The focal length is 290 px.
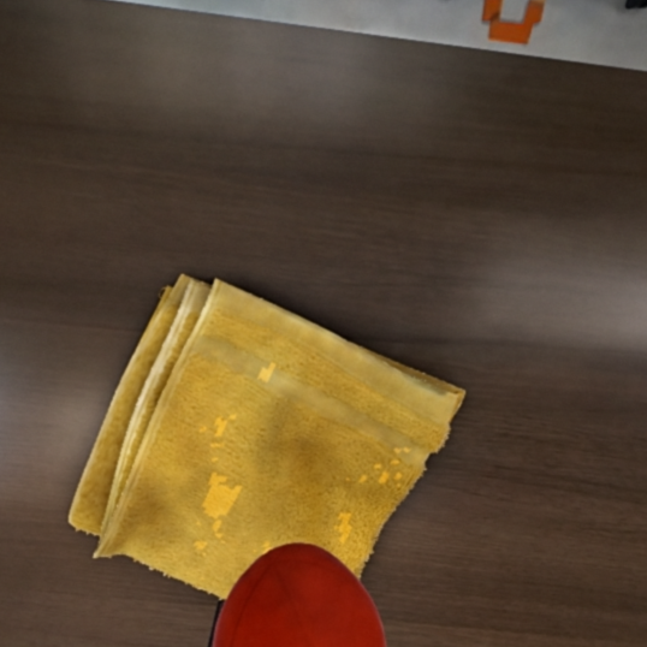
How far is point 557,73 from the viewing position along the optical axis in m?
0.20

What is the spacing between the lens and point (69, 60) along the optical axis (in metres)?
0.16

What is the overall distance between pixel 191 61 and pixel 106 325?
14.5 cm

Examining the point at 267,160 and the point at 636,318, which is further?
the point at 636,318

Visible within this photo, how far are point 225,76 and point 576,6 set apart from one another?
128.3cm

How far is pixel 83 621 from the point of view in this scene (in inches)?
5.62

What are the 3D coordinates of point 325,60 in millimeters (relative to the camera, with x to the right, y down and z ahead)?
(-5, -131, 179)

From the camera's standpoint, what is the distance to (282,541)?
146mm

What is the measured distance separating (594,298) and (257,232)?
198mm

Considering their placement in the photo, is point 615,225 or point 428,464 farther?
point 615,225

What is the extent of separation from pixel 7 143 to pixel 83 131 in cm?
4.1

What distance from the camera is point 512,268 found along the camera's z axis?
19.4cm

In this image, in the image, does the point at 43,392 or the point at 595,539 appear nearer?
the point at 43,392

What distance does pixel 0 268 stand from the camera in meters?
0.15

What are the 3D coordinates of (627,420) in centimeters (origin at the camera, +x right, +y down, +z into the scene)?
(18.2, 6.5, 20.5)

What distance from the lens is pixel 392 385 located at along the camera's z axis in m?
0.16

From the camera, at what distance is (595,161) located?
0.20 metres

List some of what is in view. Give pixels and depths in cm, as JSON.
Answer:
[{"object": "red tomato", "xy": [310, 613], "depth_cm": 6.8}, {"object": "yellow towel", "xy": [301, 407], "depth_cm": 15.2}]
